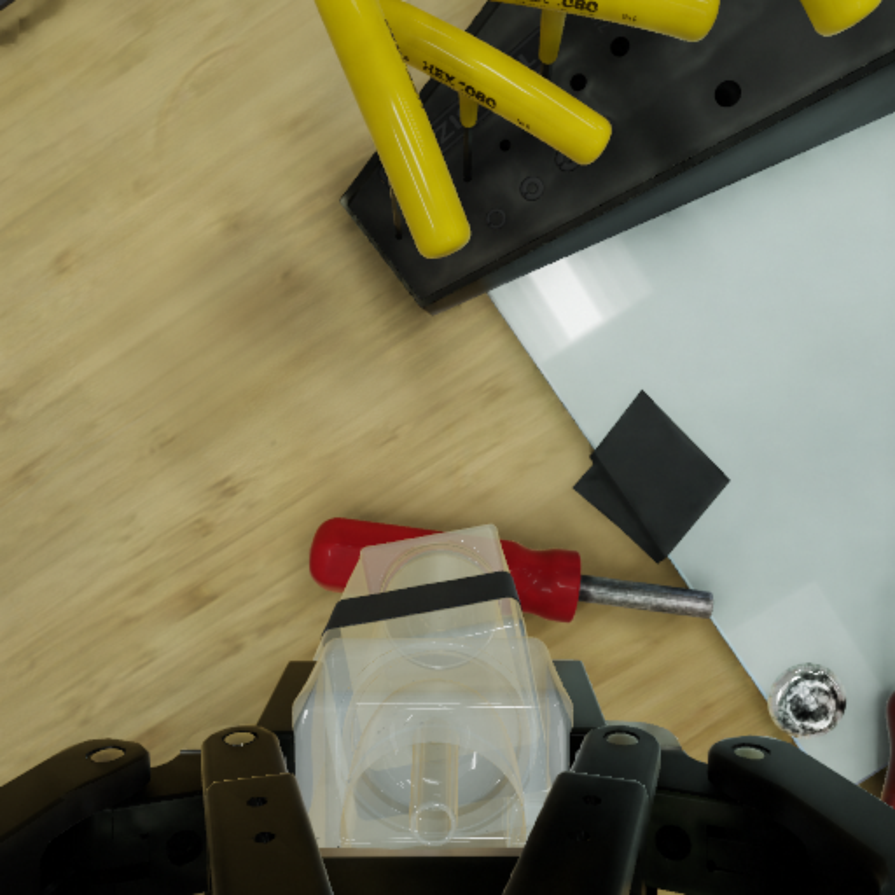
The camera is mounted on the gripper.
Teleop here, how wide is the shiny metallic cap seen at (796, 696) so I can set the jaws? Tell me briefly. Probably around 31 millimeters.
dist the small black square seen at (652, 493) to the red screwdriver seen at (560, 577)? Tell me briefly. ~53 millimeters
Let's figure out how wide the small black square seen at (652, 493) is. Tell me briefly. About 49 millimeters across.
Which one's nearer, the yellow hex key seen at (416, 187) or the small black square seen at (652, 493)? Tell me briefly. The closer one is the yellow hex key.
